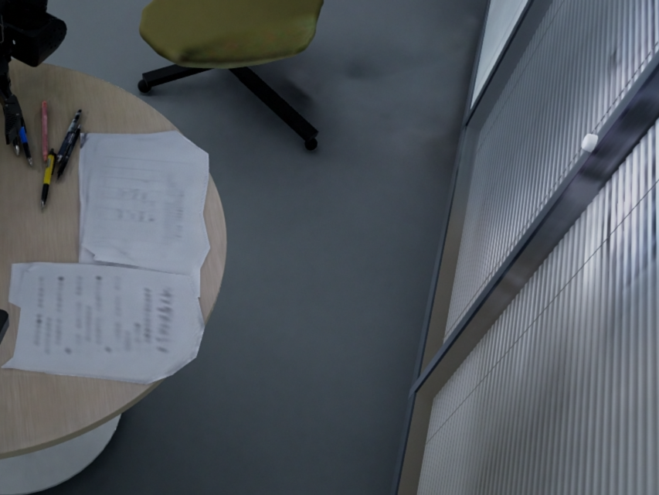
Question: camera to the spot at pixel (305, 266) distance pls
Report lengths in m. Leave out the unit.
Answer: 2.51

Question: Is the camera more than 2m away from the printed sheet located at (87, 330)?
Answer: no

Question: Please tell me the depth of the olive green chair located at (217, 33) as seen from the camera. Report lengths in m. Leave out the unit.
Answer: 2.32

Question: Report the depth value at the spot at pixel (134, 62). Report lengths in m. Leave out the unit.
Answer: 2.82

